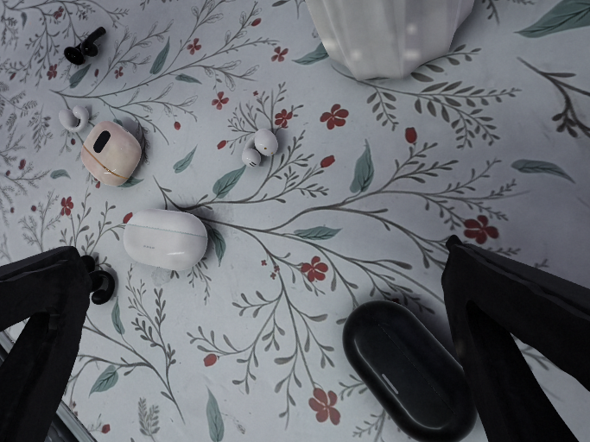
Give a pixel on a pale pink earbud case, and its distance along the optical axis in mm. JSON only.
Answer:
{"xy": [104, 141], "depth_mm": 245}

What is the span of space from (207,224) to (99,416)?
16.5cm

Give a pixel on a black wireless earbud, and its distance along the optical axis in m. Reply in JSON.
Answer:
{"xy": [97, 284], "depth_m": 0.240}

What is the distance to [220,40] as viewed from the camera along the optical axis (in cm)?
24.9

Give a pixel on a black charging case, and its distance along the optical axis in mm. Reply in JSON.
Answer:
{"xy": [415, 394], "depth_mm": 137}

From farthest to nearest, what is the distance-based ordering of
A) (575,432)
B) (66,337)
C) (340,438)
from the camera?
(340,438)
(575,432)
(66,337)

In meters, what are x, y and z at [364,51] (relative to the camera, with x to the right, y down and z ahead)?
(0.036, -0.090, 0.170)

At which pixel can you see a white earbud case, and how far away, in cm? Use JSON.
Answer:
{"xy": [154, 234], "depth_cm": 20.8}

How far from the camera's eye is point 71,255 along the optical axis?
76 mm

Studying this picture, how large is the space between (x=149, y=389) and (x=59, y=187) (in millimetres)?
209

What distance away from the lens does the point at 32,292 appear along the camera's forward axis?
0.061 meters

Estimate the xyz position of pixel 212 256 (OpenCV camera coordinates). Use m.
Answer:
(-0.059, 0.025, 0.217)

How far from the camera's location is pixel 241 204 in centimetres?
21.5

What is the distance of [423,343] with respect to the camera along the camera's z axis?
14.2 cm

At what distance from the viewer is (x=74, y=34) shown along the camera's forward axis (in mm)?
330

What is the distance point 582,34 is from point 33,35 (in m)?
0.509

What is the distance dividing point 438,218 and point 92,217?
0.888 feet

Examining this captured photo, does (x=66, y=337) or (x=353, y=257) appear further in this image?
(x=353, y=257)

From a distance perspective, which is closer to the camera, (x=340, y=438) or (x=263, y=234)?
(x=340, y=438)

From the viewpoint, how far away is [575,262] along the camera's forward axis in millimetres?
145

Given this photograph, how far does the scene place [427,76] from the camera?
18.4 cm
